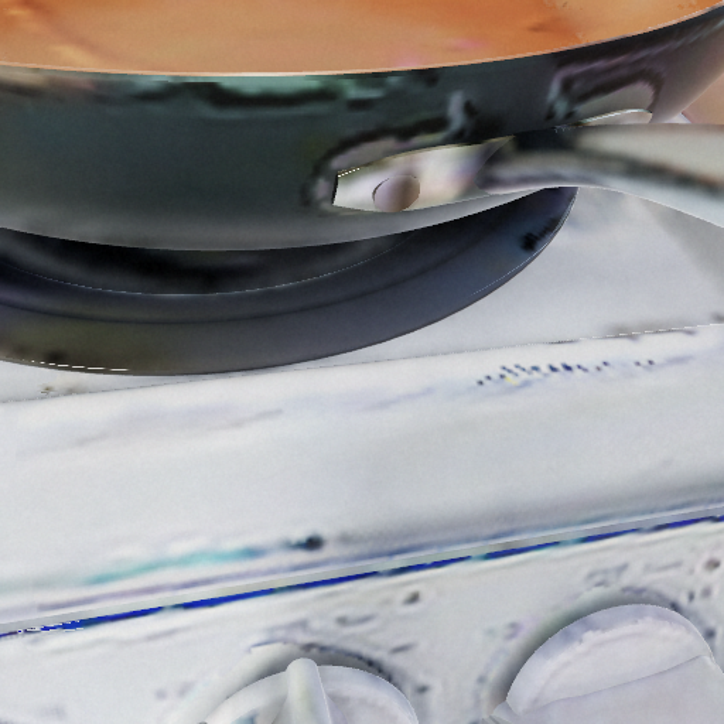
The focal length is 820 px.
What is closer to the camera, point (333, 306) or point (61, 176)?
point (61, 176)

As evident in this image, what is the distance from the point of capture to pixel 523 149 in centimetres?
12.5

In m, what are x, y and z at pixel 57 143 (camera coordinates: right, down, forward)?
(-0.045, -0.032, 0.119)

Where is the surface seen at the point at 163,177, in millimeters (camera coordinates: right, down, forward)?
(-30, -28, 125)

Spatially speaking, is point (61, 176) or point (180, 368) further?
point (180, 368)

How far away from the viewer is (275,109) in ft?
0.383

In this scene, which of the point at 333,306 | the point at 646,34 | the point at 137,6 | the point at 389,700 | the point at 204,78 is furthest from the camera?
the point at 137,6

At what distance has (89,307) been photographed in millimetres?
187

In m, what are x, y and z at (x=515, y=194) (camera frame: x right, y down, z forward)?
(0.030, -0.033, 0.159)

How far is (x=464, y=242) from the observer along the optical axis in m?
0.214

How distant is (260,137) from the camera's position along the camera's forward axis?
0.120 m

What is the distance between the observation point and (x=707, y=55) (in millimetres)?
152

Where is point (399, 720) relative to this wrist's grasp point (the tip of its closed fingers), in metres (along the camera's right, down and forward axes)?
(0.010, 0.003, 0.015)

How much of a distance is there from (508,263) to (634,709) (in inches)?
4.18

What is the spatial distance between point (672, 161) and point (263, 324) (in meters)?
0.107

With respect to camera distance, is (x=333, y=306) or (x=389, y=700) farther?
(x=333, y=306)

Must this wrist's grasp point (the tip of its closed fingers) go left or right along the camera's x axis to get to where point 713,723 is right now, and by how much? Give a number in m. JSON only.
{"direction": "right", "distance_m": 0.075}

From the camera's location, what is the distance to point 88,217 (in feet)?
0.444

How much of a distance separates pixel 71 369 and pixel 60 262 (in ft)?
0.246

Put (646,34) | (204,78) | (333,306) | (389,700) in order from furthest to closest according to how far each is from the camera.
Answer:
(333,306), (389,700), (646,34), (204,78)

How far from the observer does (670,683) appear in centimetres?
17.6

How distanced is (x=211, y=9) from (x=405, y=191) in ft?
0.541

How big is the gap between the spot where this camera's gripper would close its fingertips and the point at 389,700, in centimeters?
1.6

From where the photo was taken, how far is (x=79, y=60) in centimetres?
23.0

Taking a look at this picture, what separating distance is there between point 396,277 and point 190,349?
0.055m

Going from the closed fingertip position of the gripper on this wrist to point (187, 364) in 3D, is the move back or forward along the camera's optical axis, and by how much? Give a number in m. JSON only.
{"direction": "forward", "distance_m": 0.024}

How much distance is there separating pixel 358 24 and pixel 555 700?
204 mm
